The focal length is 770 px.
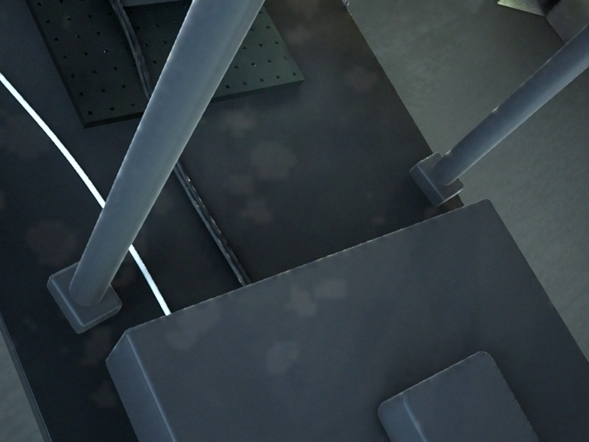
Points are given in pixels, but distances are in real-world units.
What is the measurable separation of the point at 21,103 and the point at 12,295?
22.1 centimetres

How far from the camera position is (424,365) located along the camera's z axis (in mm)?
778

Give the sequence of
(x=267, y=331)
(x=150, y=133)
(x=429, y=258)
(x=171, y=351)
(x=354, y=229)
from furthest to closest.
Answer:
(x=354, y=229) → (x=429, y=258) → (x=267, y=331) → (x=171, y=351) → (x=150, y=133)

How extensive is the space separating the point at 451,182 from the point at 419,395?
0.372 metres

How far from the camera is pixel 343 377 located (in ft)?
2.408

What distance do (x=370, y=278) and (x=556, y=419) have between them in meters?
0.250

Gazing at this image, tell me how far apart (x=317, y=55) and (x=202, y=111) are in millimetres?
604

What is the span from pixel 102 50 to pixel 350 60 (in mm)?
351

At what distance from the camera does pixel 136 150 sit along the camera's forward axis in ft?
1.675

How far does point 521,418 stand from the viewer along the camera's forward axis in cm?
73.3

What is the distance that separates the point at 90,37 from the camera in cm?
89.1

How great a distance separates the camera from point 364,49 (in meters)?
1.092

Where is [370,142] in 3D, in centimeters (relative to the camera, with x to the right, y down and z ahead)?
(10.1, -10.4, 101.4)

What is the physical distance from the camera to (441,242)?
86.3 cm

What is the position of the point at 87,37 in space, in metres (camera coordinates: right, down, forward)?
(-0.240, -0.212, 0.889)

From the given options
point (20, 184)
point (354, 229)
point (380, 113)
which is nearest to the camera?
point (20, 184)

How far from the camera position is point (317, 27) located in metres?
1.074

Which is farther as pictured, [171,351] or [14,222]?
[14,222]

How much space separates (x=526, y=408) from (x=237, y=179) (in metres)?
0.405

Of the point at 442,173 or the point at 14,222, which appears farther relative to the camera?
the point at 442,173

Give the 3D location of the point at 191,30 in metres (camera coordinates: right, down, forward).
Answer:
(-0.055, -0.101, 0.410)

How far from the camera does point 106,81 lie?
0.872 metres

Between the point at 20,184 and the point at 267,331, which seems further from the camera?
the point at 20,184
